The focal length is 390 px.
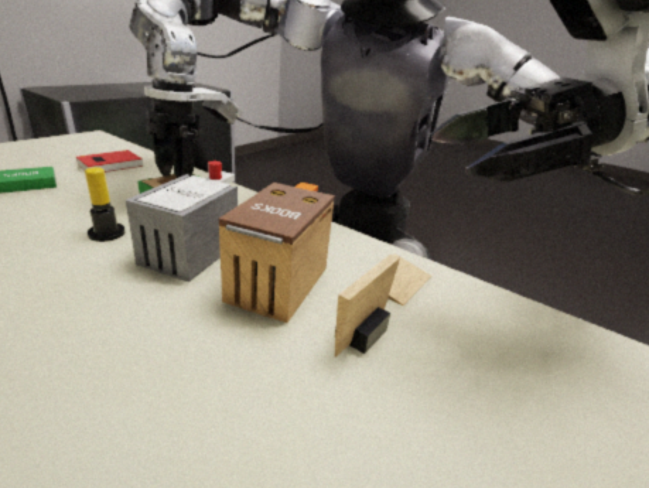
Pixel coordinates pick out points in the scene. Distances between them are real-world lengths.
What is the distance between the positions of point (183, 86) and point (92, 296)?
0.285 metres

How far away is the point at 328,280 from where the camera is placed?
45.6cm

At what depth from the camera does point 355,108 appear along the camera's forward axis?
0.631 m

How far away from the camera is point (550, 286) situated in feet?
6.547

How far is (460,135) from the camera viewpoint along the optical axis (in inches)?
14.19

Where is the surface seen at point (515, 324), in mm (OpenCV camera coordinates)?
(202, 85, 418)

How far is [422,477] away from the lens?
0.261 metres

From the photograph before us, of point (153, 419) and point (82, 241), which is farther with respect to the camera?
point (82, 241)

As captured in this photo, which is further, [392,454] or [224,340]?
[224,340]

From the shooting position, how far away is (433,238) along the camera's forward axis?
92.70 inches

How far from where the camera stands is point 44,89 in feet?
6.296

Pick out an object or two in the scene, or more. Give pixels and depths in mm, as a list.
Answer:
- large crate (289, 234): 341 mm
- light brown board (357, 293): 319 mm
- box lid (45, 178): 601 mm
- grey crate (153, 245): 421 mm
- holder (103, 234): 486 mm
- red book (135, 160): 723 mm

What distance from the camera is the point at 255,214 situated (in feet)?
1.214

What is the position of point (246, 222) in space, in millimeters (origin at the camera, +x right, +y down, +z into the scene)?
(-71, -19, 352)

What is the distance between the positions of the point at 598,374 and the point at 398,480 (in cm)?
23.3

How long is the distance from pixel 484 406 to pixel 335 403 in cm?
12.1

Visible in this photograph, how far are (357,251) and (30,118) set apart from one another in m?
2.223

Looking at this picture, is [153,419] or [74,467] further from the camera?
[153,419]
